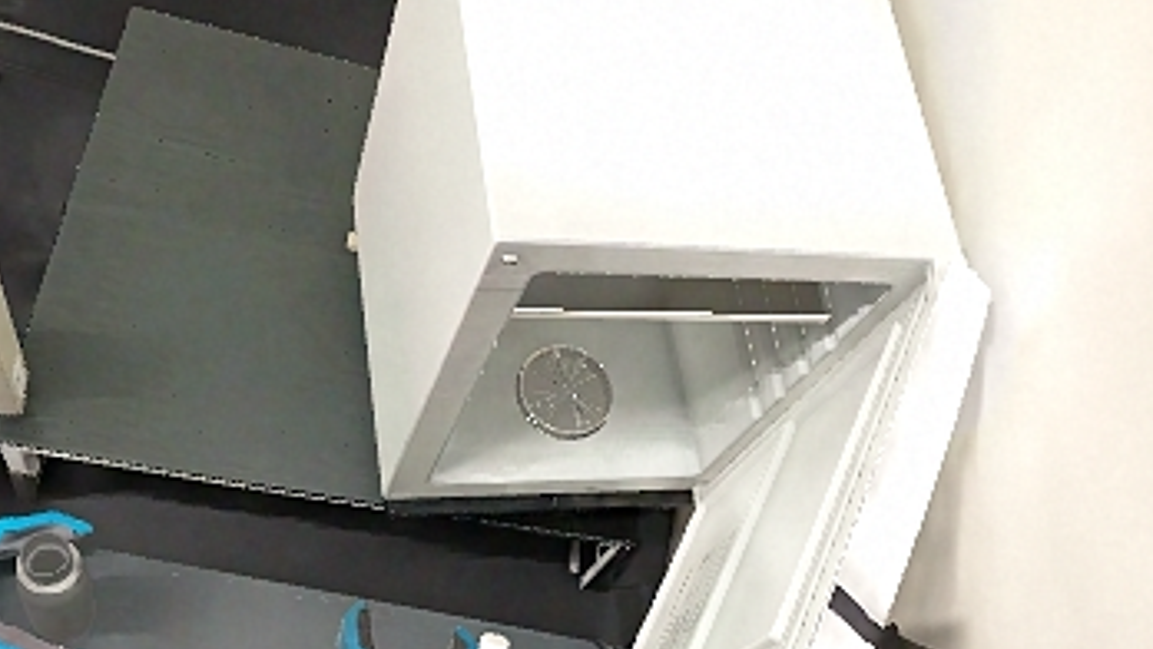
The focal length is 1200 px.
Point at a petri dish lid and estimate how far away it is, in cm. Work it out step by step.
Location: (561, 408)
Edge pixels: (517, 392), (612, 392)
Size in pixels = 612 - 517 = 95 px
Real size ~ 9.2 cm
Distance from the camera = focal length * real size / size in pixels = 1200 * 9.2 / 95 = 116.2 cm
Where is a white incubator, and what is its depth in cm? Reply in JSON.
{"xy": [607, 38], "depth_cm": 79.7}
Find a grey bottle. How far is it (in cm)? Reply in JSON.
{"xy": [51, 581], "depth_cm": 88.4}
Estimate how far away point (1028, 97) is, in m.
0.835
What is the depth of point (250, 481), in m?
1.105
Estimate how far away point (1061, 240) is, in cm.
76.6
